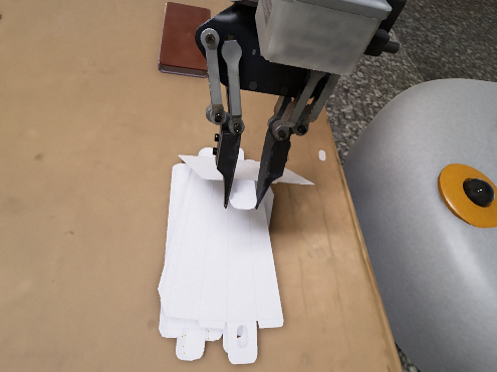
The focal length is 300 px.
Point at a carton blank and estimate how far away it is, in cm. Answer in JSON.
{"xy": [211, 261], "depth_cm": 36.2}
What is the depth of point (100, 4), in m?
0.549
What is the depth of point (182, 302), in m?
0.333
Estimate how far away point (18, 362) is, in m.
0.288
